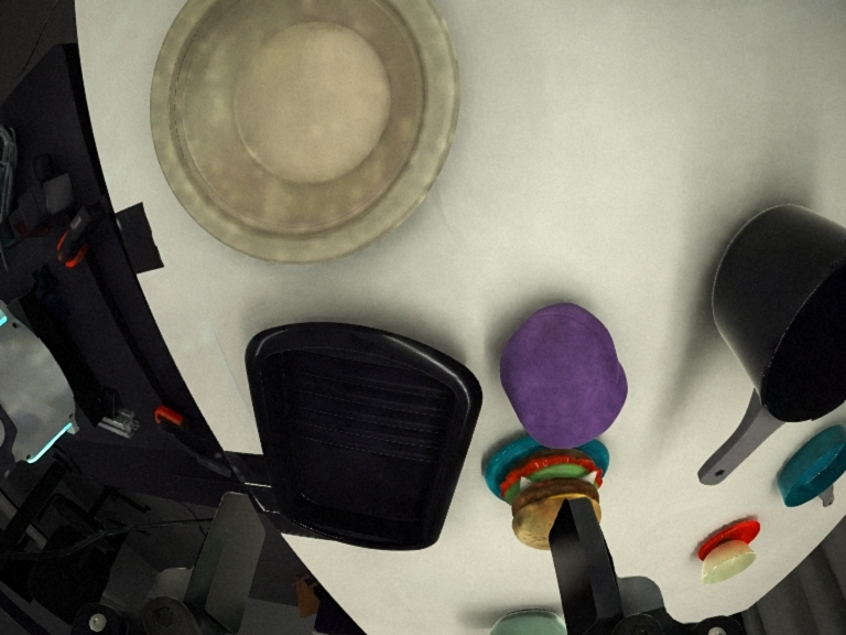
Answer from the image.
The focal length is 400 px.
- Tell me the distance between the camera and the black grill tray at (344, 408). Answer in cm.
- 28.6cm.
- How far off is point (455, 115) from the fingertips in each gripper direction (cm)?
- Right 1.8cm, up 10.2cm, forward 9.5cm.
- How far ahead, along the approach direction, is the black saucepan at (768, 320) from the gripper fingers (cm)?
- 5.1cm.
- If the end effector travels 17cm straight along where it's pointed, does it stop short of the cream bowl at (339, 116)?
- No.
